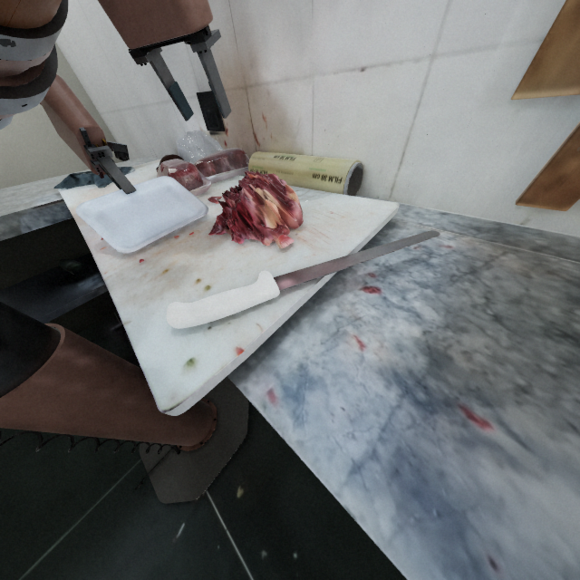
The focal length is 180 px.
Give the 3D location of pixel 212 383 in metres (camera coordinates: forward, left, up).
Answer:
(0.174, 0.075, -0.091)

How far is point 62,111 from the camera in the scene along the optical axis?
0.308 metres

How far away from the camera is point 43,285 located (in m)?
1.036

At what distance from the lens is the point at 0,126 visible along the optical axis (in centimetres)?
9.9

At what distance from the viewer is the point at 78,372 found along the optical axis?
0.373 m

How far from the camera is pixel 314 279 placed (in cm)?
24.3

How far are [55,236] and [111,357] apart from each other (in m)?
1.285

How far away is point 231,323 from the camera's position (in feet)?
0.702

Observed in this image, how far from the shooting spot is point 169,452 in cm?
84.1

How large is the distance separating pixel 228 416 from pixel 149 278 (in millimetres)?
918

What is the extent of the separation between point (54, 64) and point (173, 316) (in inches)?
7.07

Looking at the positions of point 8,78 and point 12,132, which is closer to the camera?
point 8,78

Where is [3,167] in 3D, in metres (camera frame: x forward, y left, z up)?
(1.248, 1.996, 0.855)

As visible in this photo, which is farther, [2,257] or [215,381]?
[2,257]

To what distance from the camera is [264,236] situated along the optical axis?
33.3 centimetres

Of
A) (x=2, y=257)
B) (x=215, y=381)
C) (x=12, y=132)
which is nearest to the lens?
(x=215, y=381)

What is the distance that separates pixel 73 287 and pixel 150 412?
98.7 centimetres
